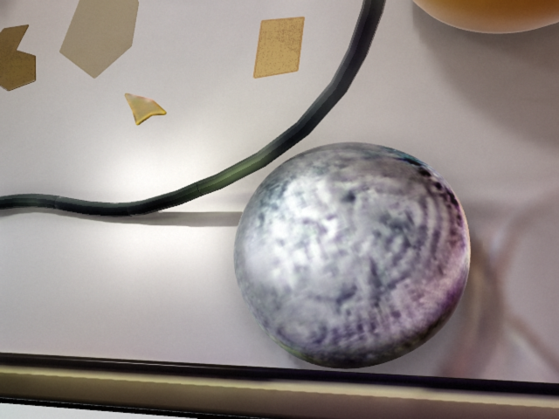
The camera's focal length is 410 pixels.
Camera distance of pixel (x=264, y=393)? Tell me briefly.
3.8 inches, roughly.

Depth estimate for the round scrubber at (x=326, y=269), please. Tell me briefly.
Estimated at 4.9 inches.

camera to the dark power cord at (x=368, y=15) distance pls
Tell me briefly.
Estimated at 4.6 inches.

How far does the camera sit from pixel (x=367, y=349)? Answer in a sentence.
It's roughly 4.6 inches from the lens.

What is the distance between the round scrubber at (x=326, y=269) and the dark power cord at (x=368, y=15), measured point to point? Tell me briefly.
approx 3.0 inches

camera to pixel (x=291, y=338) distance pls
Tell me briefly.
Close to 4.8 inches.

